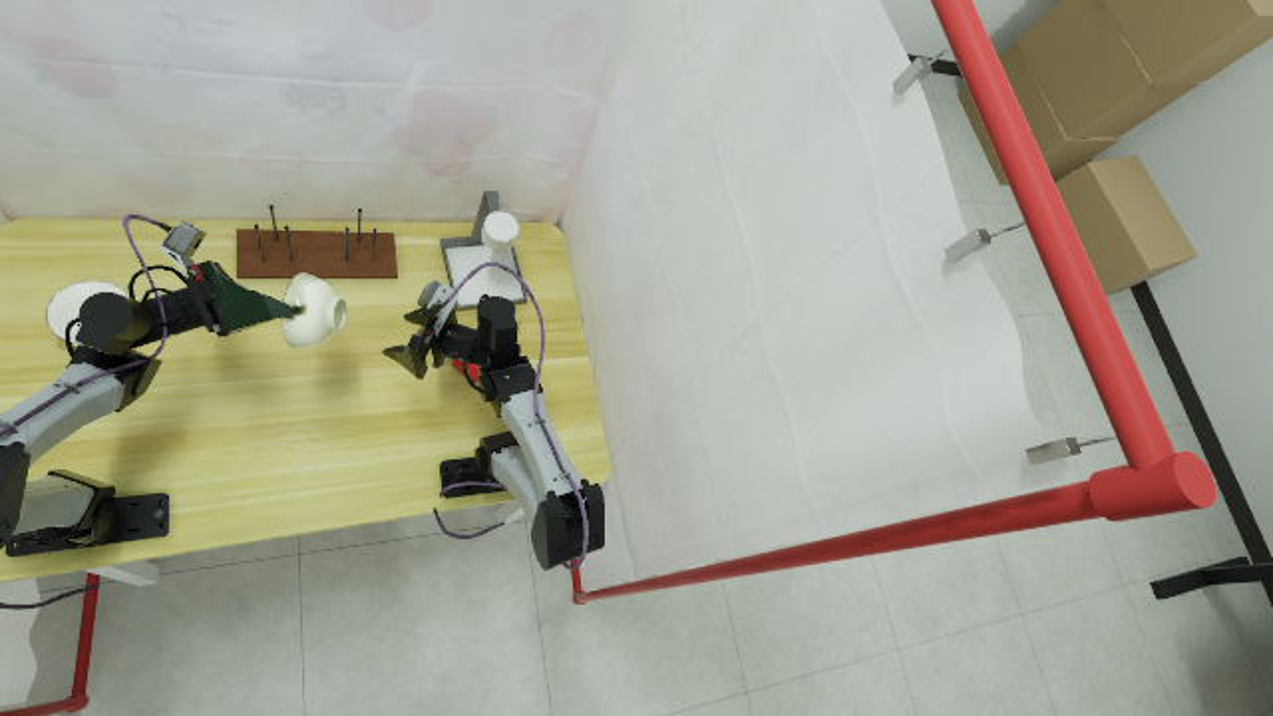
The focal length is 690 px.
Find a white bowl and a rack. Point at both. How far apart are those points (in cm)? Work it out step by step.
White bowl: pixel (321, 309), depth ≈ 101.4 cm
Rack: pixel (299, 247), depth ≈ 132.6 cm
Offset in the image plane ≈ 23.0 cm
Depth offset = 132.6 - 101.4 = 31.2 cm
Total distance = √(offset in the image plane² + depth offset²) = √(23.0² + 31.2²) = 38.8 cm
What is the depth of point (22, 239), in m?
1.17
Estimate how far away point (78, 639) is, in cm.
158.3
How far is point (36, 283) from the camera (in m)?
1.16
